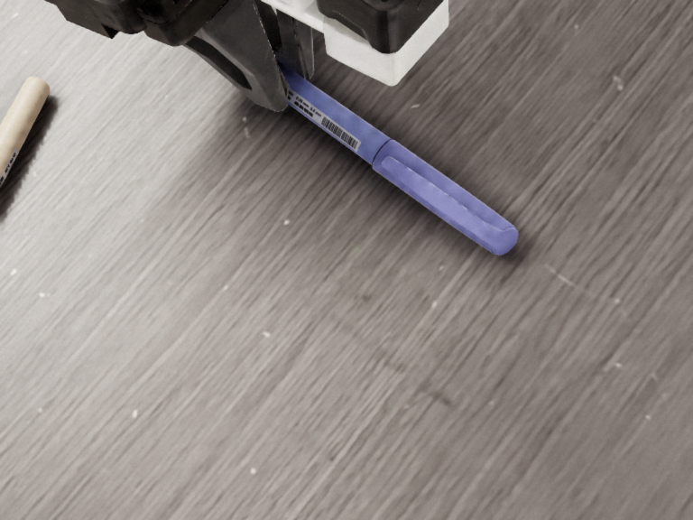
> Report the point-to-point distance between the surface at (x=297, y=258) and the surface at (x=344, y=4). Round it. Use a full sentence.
distance from the surface at (x=297, y=258) to the surface at (x=344, y=4) is roughly 14 centimetres
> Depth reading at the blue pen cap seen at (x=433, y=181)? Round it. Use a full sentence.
The blue pen cap seen at (x=433, y=181) is at a depth of 61 centimetres.
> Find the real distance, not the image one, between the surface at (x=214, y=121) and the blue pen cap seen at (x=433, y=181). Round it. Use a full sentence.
In the real scene, the surface at (x=214, y=121) and the blue pen cap seen at (x=433, y=181) are separated by 9 centimetres, point to point.
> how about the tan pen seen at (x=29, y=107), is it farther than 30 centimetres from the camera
Yes.
